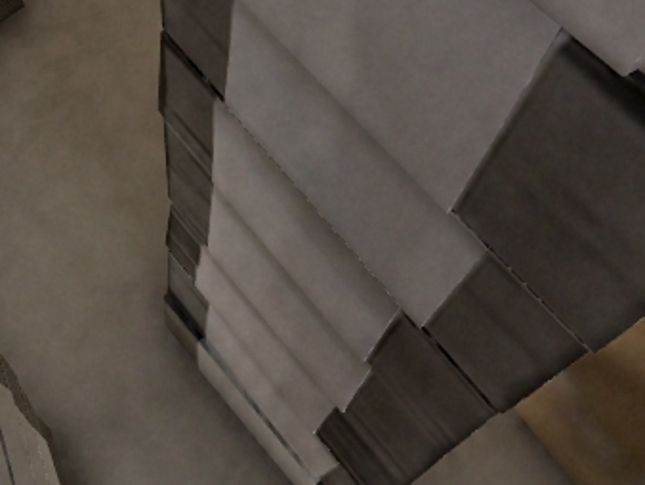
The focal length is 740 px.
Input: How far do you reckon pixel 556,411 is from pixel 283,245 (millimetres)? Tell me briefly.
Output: Just about 145 millimetres.
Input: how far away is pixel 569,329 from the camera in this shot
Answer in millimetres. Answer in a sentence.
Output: The depth is 92 millimetres.
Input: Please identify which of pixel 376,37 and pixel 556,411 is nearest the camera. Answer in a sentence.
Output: Pixel 376,37 is in front.
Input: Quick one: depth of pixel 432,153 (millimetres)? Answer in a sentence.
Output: It's 93 millimetres away.
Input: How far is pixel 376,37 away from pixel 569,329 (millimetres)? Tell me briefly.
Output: approx 42 millimetres
